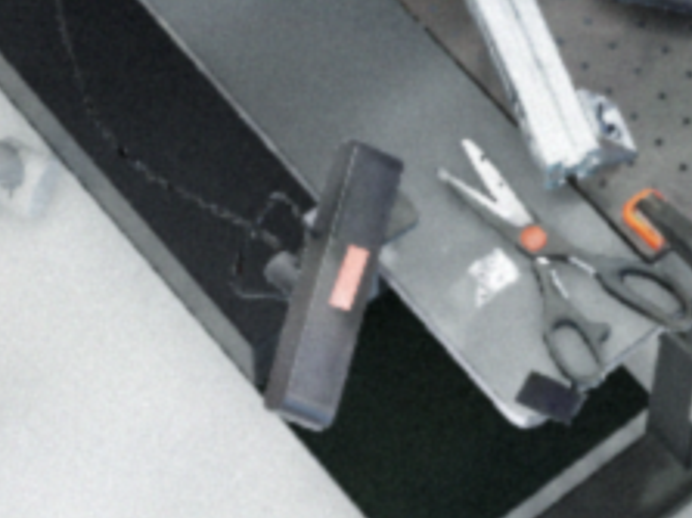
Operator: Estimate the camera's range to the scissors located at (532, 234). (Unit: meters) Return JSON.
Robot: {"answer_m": 2.45}
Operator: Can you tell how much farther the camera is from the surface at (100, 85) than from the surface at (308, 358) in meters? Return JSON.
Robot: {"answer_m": 1.02}
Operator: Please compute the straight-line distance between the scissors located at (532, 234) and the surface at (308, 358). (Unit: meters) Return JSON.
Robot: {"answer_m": 0.35}
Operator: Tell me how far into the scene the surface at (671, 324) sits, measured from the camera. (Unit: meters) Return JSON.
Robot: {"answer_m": 2.43}
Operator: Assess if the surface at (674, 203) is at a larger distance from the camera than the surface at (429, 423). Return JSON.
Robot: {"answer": false}
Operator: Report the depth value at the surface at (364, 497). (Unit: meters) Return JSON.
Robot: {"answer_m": 3.10}
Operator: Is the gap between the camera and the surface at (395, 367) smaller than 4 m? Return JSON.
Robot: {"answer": true}
